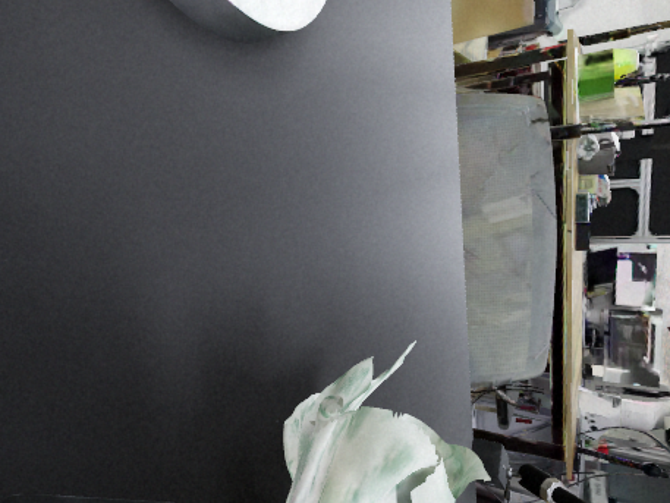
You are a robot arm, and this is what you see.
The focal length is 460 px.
**When you look at this photo, can you tell me which of the two, pixel (389, 247) or pixel (109, 75), is positioned farther away from the camera that took it?**
pixel (389, 247)

**Does pixel (292, 393) sit beyond the 300 mm mark from the camera? Answer yes or no.**
No

**Estimate the distance from the camera to pixel (22, 71). (Unit: mm)**
125

